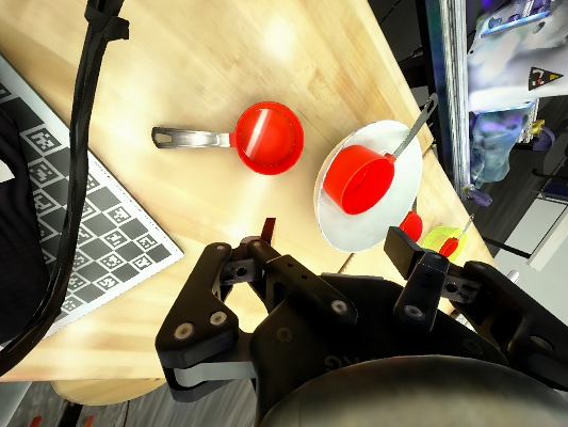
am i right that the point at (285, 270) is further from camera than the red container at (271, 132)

No.

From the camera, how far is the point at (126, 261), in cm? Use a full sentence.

Relative to the camera, the point at (126, 261) sits at a depth of 23.3 cm.

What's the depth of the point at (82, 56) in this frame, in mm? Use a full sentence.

The range from the camera to the point at (82, 56) is 79 mm.

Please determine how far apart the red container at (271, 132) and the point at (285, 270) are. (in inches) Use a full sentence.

The estimated distance from the point at (285, 270) to the red container at (271, 132) is 7.7 in.

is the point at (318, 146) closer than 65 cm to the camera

Yes.

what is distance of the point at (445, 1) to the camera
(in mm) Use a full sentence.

Measured from the camera, the point at (445, 1) is 322 mm away.

